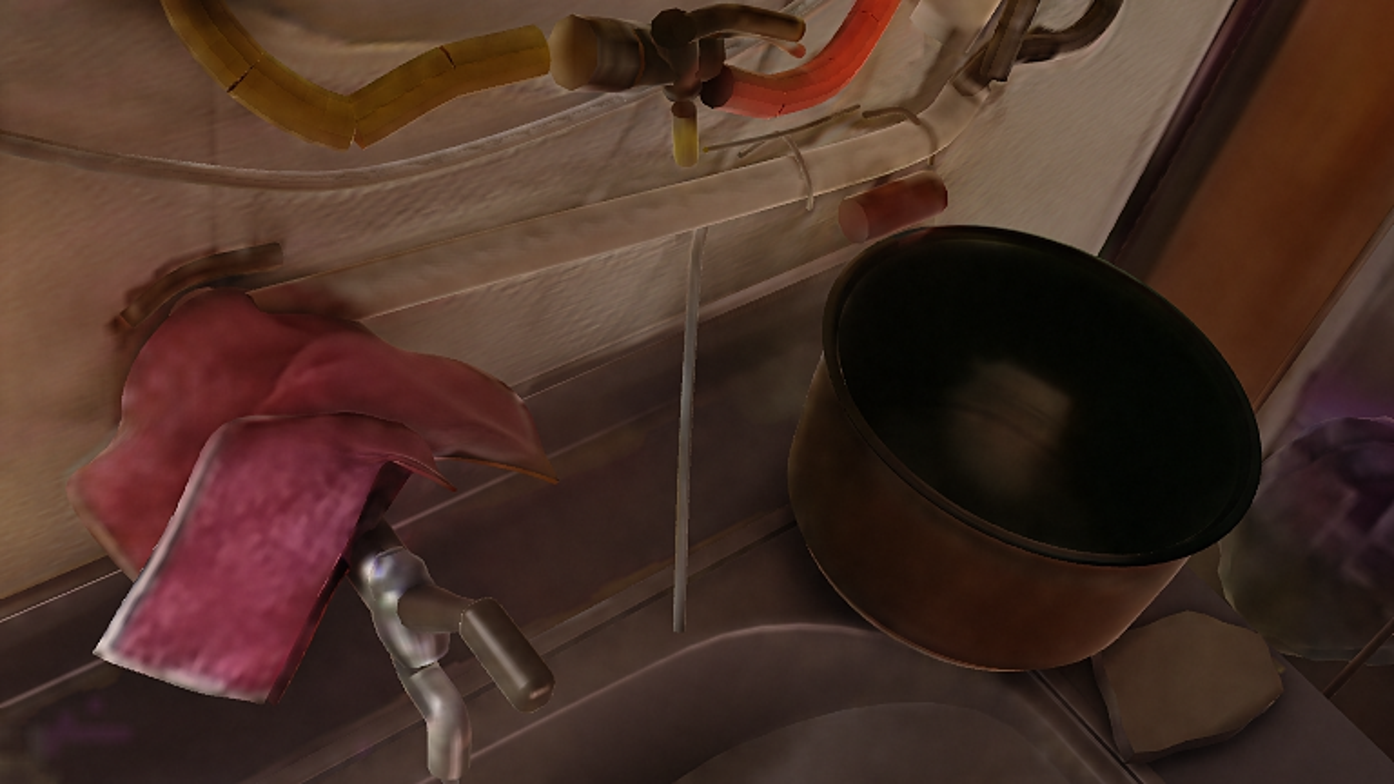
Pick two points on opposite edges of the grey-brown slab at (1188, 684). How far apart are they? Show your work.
True size: about 7.6 cm
Edges: (1167, 617), (1208, 744)
Size in pixels = sqrt((1208 - 1167)^2 + (744 - 617)^2) = 133 px
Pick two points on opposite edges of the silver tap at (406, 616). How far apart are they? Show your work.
True size: about 9.0 cm
Edges: (369, 530), (470, 763)
Size in pixels = sqrt((470 - 369)^2 + (763 - 530)^2) = 254 px
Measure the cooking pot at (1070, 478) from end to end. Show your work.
True size: about 22.4 cm
Edges: (836, 279), (1154, 596)
Size in pixels = sqrt((1154 - 836)^2 + (596 - 279)^2) = 449 px
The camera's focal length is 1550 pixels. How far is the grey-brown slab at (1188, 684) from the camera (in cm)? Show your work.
Distance from the camera = focal length * true size / size in pixels = 1550 * 7.6 / 133 = 88.6 cm
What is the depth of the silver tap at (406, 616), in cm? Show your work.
Distance from the camera = focal length * true size / size in pixels = 1550 * 9.0 / 254 = 54.9 cm
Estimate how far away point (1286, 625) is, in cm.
184.2
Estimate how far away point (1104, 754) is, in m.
0.806
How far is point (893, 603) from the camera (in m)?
0.780
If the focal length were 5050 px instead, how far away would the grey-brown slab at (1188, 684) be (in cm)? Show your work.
Distance from the camera = focal length * true size / size in pixels = 5050 * 7.6 / 133 = 288.6 cm
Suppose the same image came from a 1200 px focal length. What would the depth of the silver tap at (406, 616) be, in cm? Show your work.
Distance from the camera = focal length * true size / size in pixels = 1200 * 9.0 / 254 = 42.5 cm
